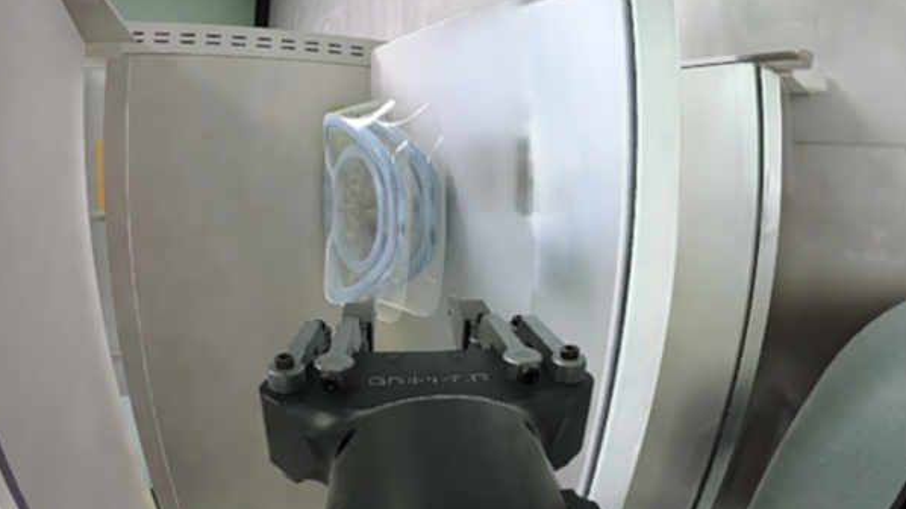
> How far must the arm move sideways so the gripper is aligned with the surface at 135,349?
25.9 cm left
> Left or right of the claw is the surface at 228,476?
left
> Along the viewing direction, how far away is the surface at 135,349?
~38.1 cm
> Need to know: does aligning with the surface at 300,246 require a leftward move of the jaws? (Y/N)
Y
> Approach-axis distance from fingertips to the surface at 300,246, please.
~23.4 cm
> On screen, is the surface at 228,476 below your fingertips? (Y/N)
Y
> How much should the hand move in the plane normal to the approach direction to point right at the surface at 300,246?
10.2 cm left; 2.1 cm down
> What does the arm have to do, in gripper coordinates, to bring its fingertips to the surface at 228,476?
19.7 cm left; 28.7 cm down; 18.1 cm forward
